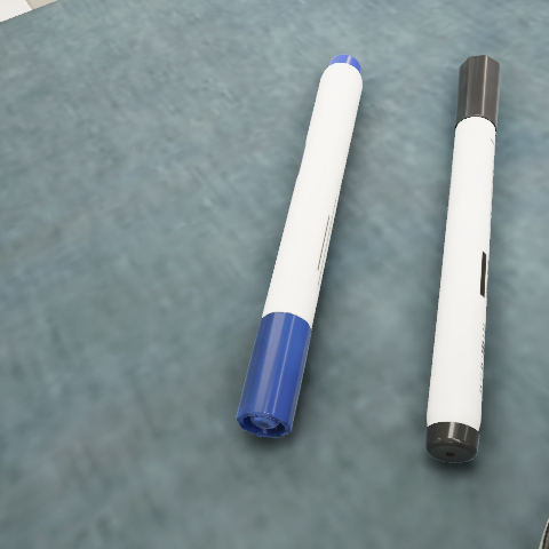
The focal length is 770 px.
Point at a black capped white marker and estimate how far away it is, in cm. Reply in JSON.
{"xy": [460, 251], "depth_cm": 22.9}
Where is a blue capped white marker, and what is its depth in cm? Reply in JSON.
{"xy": [331, 145], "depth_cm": 25.7}
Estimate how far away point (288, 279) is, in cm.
22.4
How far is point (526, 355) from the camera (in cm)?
22.3
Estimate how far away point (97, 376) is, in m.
0.226
